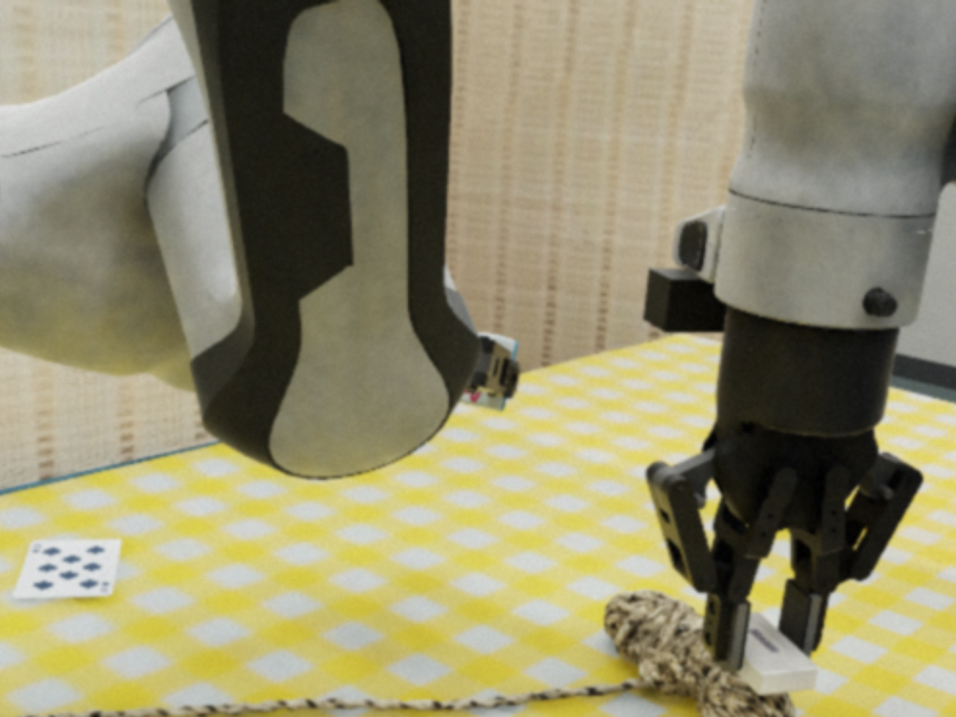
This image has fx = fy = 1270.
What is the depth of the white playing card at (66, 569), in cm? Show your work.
Physical size ≈ 5.5 cm
Edge pixels: (23, 569), (116, 569)
Apparent size = 116 − 23 = 93 px
Distance from the camera = focal length × physical size / apparent size = 1270 × 5.5 / 93 = 75.1 cm
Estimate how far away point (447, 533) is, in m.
0.908
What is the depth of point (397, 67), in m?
0.310
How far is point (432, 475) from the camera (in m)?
1.020
